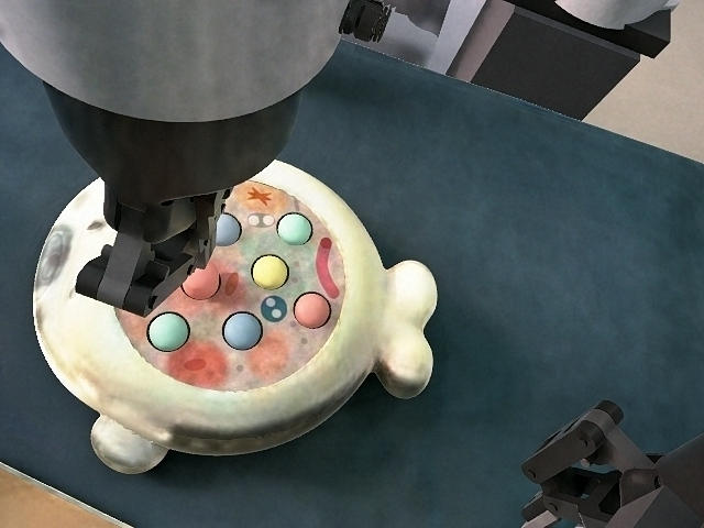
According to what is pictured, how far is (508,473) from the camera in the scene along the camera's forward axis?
395 millimetres

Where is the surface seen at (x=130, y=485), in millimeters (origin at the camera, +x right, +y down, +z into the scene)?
(-131, 131, 341)

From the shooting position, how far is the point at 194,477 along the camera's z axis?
1.148 feet

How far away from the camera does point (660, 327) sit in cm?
46.8

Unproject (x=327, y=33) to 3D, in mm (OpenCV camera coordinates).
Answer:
(-6, -52, 129)

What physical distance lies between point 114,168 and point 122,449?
0.217 meters

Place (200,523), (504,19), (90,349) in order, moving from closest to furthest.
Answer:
(90,349), (200,523), (504,19)

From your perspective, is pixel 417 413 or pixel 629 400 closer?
pixel 417 413

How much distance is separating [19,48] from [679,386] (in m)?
0.484

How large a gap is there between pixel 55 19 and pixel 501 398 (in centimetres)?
37.6

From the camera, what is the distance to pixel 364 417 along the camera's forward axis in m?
0.387

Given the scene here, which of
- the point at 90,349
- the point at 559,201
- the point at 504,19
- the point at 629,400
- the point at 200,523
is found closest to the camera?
the point at 90,349

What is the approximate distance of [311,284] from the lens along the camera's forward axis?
36.0 centimetres

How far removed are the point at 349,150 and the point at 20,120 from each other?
0.239 m

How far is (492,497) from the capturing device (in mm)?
386

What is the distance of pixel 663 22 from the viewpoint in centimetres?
57.9

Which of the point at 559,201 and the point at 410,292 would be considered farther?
the point at 559,201

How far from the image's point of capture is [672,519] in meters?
0.167

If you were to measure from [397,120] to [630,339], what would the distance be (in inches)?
10.14

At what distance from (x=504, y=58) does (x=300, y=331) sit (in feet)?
1.406

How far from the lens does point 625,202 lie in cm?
50.8

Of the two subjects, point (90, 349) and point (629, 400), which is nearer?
point (90, 349)

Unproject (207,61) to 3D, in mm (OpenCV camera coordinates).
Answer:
(-28, -39, 112)
